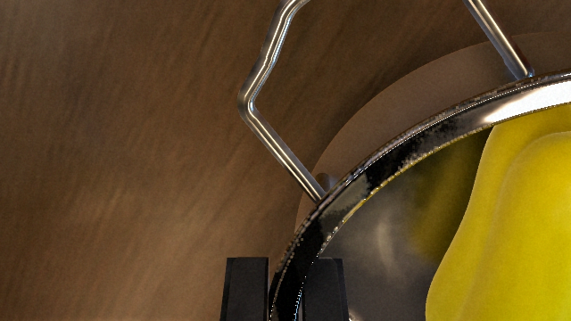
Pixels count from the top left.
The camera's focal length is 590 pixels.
Input: Which is closer: point 430,40, point 433,177?
Output: Point 433,177.
Input: Which is closer: point 542,278, point 28,150?
Output: Point 542,278.
Input: Work out how far point 28,150 is from point 60,237. Measure in mm.
Output: 31 millimeters.
Input: For the log: distance between point 433,177 and point 168,304 (mm)?
Output: 108 millimeters.
Input: how about point 60,237, is it farther than 350 millimeters from the camera
Write 1 for yes and 0 for no.
Output: 0
Input: distance camera point 122,233
Measure in mm.
Output: 173 millimeters.
